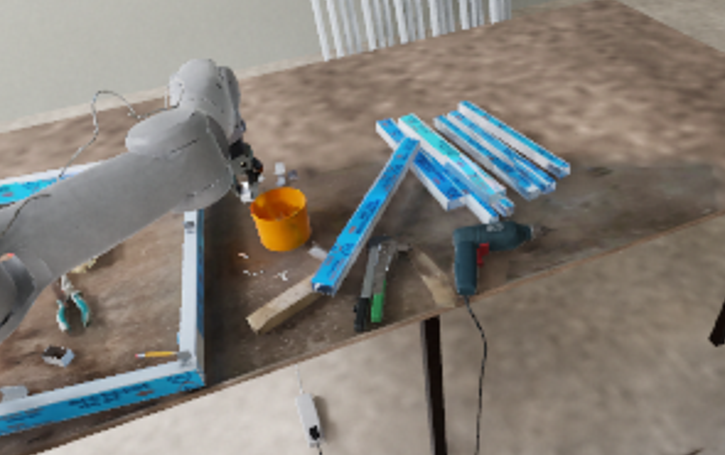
Distance of the pale wood block seen at [274, 318] from the lens?
About 1.11 meters
Estimate how far from the lens the long blue filmed tube seen at [399, 161] is.
About 1.43 meters
Estimate the true distance between the long blue filmed tube seen at [399, 161] and the dark teal electric drill seen at [468, 247].
About 0.35 meters
